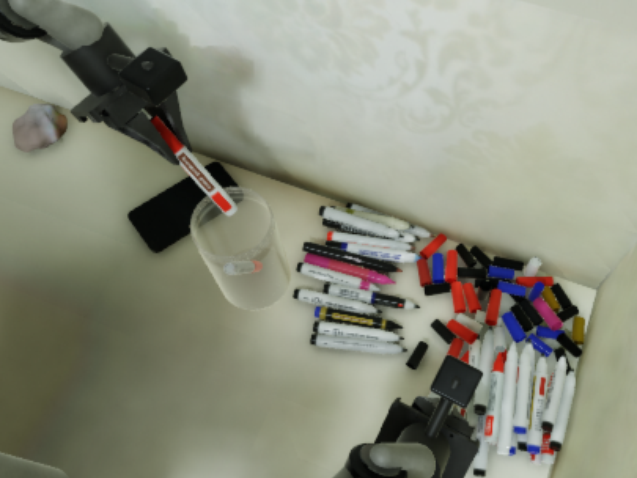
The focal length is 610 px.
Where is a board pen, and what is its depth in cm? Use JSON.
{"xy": [189, 164], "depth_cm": 65.7}
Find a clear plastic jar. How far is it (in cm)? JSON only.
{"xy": [261, 261], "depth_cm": 73.8}
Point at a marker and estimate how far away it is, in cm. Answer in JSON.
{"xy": [482, 397], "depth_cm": 77.2}
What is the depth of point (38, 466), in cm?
58.6
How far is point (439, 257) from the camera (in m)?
0.874
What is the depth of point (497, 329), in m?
0.828
